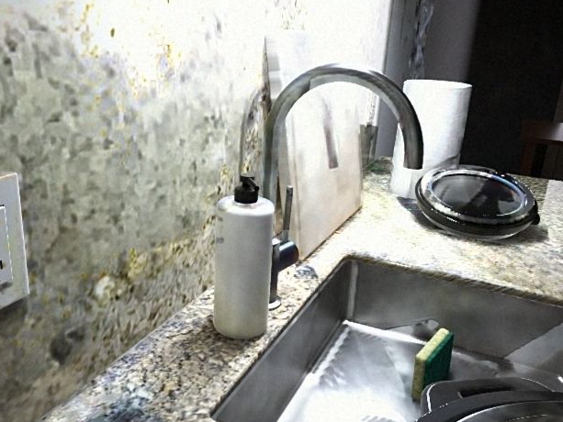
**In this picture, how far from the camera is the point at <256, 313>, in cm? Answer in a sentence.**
Relative to the camera, the point at <256, 313> sits at a depth of 69.1cm.

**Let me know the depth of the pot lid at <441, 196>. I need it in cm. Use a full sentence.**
The distance between the camera and the pot lid at <441, 196> comes out to 119.3cm.

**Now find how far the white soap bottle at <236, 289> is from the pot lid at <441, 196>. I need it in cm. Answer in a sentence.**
The distance separating the pot lid at <441, 196> and the white soap bottle at <236, 289> is roughly 67.0cm.

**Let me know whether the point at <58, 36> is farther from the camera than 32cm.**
Yes.

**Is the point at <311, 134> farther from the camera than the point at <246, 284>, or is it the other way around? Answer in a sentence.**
In terms of distance to the camera, between the point at <311, 134> and the point at <246, 284> the larger belongs to the point at <311, 134>.

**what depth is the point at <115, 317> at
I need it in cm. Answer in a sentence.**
Relative to the camera, the point at <115, 317> sits at a depth of 62.2cm.

